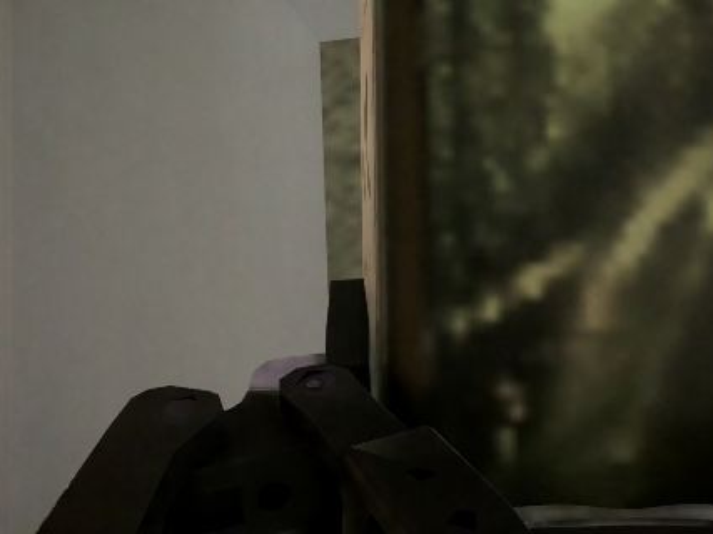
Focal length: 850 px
The estimated depth of the surface at (443,37) from the camera is 12.5 cm.
The distance from the camera to the surface at (608,272) is 12.3 cm.
The distance from the camera to the surface at (122,413) is 11.5 cm.
